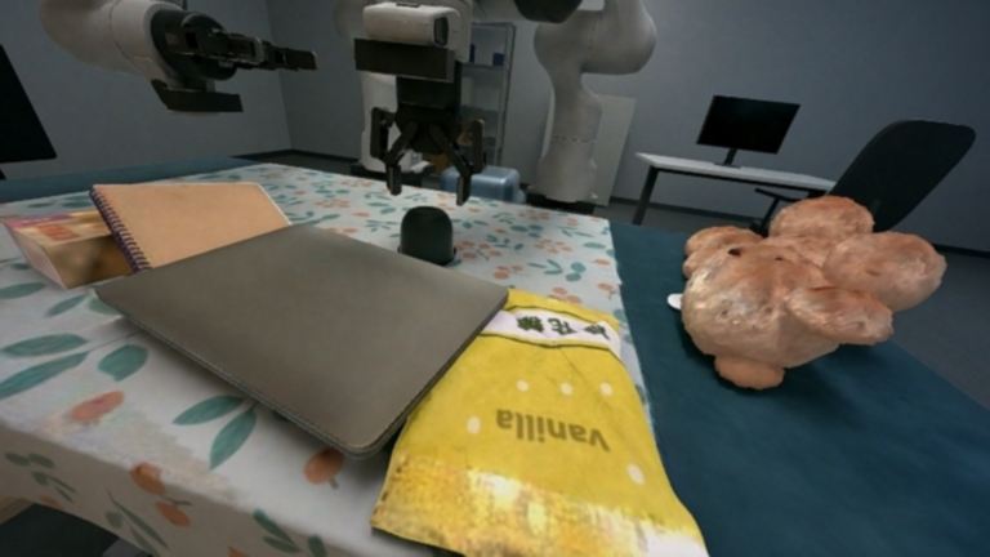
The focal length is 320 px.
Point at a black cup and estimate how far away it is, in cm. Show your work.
Location: (424, 234)
Endpoints: (399, 234), (453, 234)
Size in pixels = 453 - 399 = 54 px
Actual size ~ 7.2 cm
Depth = focal length * actual size / size in pixels = 320 * 7.2 / 54 = 42.7 cm
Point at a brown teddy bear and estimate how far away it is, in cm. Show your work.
Location: (861, 280)
Endpoints: (686, 330), (914, 234)
Size in pixels = sqrt((914 - 686)**2 + (330 - 234)**2) = 247 px
Actual size ~ 24.9 cm
Depth = focal length * actual size / size in pixels = 320 * 24.9 / 247 = 32.3 cm
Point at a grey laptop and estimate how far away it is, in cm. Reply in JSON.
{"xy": [349, 377], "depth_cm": 21.1}
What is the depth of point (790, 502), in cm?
21.1
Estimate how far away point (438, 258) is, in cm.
44.4
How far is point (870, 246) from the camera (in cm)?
33.0
